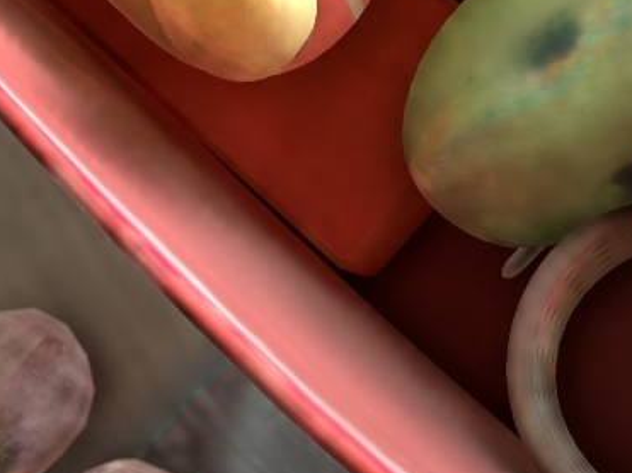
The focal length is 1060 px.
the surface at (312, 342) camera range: 20 cm
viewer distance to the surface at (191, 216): 22 cm
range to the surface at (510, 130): 21 cm
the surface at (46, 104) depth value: 21 cm
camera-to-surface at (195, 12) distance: 19 cm
